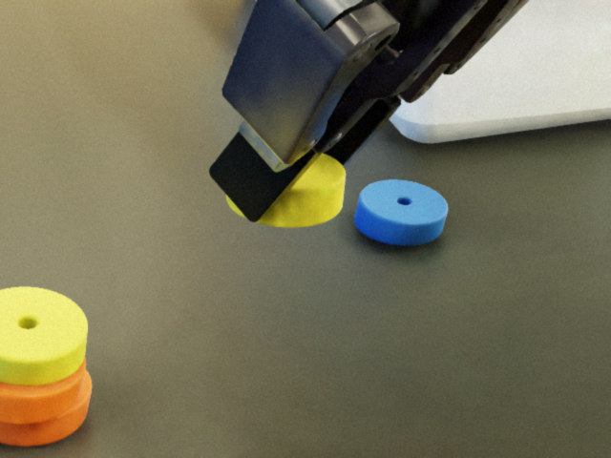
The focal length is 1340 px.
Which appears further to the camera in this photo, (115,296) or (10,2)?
(10,2)

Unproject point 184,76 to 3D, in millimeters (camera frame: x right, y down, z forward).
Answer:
(-60, -76, 664)

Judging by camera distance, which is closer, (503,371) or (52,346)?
(52,346)

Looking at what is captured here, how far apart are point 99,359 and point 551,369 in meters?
0.16

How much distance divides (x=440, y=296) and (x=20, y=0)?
1.141 feet

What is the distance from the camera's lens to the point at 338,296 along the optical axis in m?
0.50

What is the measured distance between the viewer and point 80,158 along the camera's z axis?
0.58 meters

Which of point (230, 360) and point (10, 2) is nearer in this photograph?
point (230, 360)

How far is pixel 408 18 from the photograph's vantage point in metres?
0.33

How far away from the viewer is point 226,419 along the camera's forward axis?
0.43m

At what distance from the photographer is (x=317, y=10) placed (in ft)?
0.98

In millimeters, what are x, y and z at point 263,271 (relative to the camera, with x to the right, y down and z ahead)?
(-16, 16, 508)

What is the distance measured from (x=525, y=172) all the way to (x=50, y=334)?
27.5 centimetres

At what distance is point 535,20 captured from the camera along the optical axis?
59.0cm

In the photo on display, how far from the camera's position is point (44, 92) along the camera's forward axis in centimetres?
63.4

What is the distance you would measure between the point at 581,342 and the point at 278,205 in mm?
149

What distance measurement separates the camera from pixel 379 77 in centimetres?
34.7
